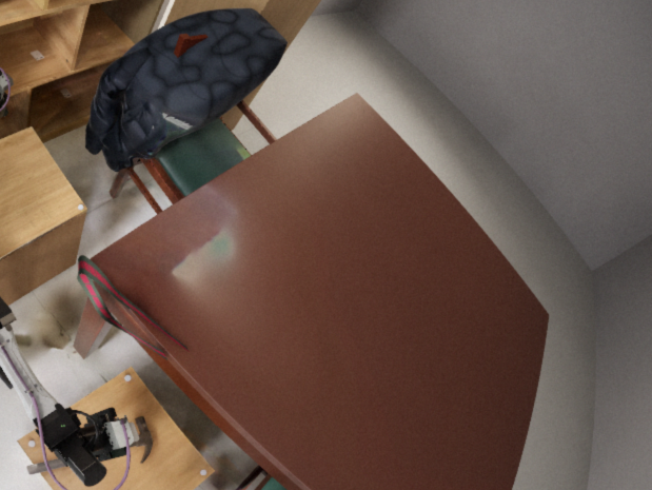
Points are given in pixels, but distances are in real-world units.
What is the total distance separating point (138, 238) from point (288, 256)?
41.4 cm

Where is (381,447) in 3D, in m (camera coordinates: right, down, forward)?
(0.160, 0.537, 1.060)

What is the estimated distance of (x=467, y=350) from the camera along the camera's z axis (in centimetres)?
145.3

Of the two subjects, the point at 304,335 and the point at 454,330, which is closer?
the point at 304,335

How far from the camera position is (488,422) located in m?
1.349

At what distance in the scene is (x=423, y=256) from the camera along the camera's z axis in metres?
1.553

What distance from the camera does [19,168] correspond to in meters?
1.088

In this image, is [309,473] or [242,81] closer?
[309,473]

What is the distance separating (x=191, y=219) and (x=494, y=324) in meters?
1.238

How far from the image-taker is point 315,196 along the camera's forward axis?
136.3cm

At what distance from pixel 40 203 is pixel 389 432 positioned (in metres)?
1.212

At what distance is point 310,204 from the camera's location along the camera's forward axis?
4.365ft

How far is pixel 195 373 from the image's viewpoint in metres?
0.873

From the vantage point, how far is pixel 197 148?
1.559m

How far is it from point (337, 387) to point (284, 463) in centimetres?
25.1

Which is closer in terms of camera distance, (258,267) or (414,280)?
(258,267)

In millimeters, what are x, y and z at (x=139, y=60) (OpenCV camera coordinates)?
(-584, -587, 1187)

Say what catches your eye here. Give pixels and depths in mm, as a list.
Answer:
- striped strap (85, 273): 831 mm
- light wooden box (19, 206): 1045 mm
